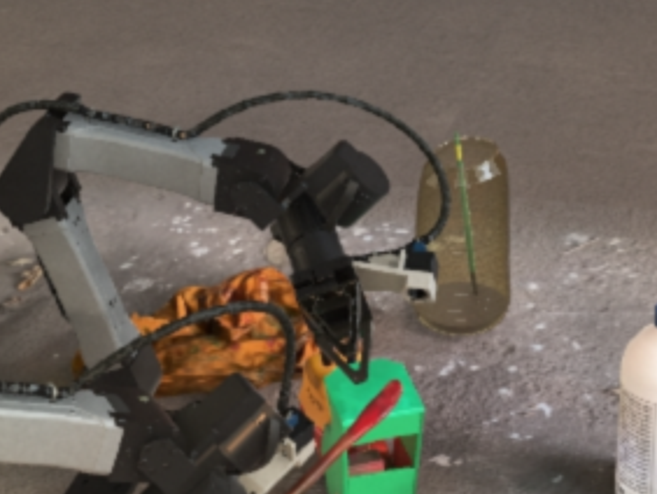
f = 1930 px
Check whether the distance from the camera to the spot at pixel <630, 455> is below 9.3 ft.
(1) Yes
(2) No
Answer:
1
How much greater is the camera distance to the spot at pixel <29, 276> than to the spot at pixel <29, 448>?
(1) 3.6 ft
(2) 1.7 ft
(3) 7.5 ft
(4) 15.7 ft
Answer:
1
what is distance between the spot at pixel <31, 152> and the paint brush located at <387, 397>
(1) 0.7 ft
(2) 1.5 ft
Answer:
2
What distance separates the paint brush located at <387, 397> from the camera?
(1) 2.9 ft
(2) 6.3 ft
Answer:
2
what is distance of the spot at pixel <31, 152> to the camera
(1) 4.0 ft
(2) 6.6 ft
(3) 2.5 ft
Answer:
2
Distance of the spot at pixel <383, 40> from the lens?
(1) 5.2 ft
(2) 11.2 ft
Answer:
2
